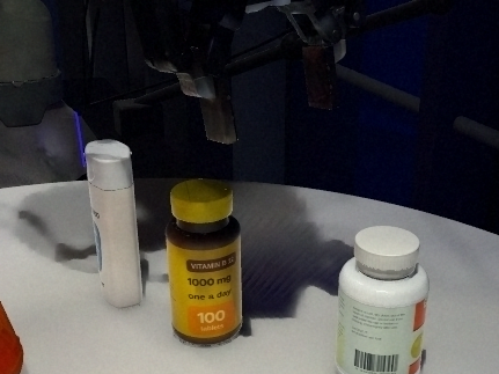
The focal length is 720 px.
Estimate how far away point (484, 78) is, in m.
1.434
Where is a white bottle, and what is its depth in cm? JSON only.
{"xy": [396, 324], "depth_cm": 42.8}
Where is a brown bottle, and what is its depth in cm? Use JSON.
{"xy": [217, 299], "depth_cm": 48.0}
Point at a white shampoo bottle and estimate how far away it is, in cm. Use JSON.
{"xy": [120, 269], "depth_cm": 52.1}
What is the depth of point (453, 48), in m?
1.368
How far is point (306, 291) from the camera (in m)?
0.564
